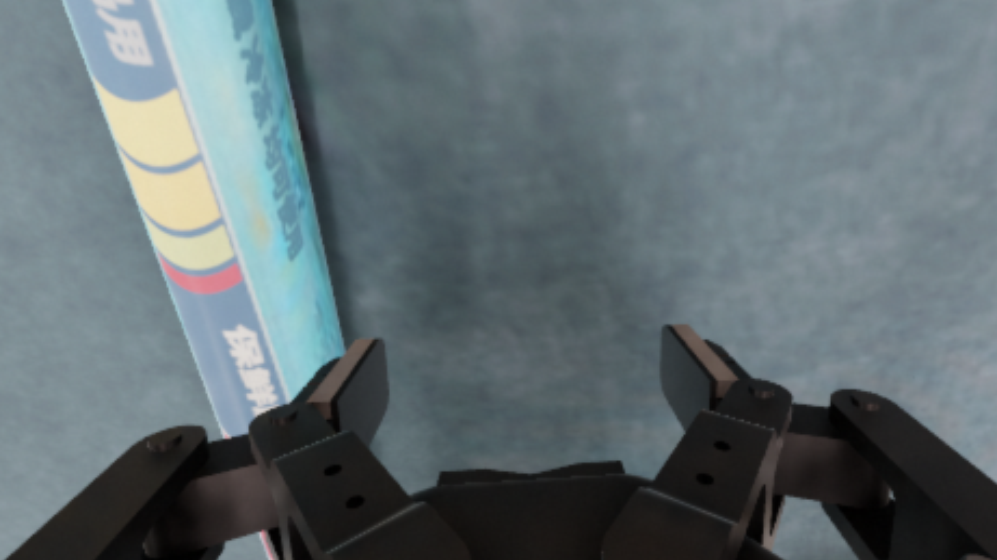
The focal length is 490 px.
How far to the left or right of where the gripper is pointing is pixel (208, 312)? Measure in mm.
left: 101 millimeters

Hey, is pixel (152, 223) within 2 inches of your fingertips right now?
no

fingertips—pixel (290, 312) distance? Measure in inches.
3.3 inches

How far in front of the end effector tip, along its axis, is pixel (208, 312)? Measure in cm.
1.6 centimeters

